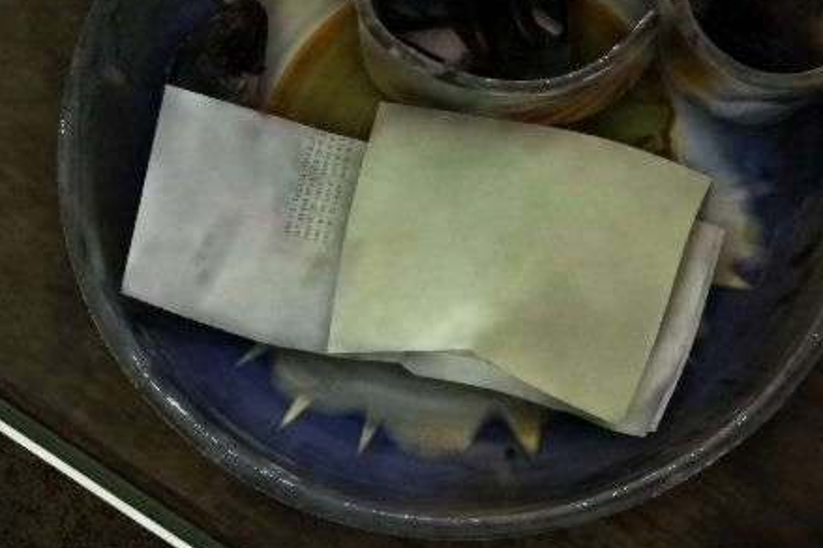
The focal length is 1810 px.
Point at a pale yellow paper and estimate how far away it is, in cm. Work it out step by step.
Location: (587, 229)
Endpoints: (348, 215), (669, 296)
Size in pixels = √((669 - 348)² + (296 - 215)²) = 331 px
True size ≈ 11.2 cm
Distance from the camera = focal length · true size / size in pixels = 1810 · 11.2 / 331 = 61.2 cm
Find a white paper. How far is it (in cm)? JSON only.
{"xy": [246, 177], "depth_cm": 63.6}
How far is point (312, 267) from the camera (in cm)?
63.0
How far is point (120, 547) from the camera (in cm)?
141.8
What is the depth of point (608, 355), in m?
0.600
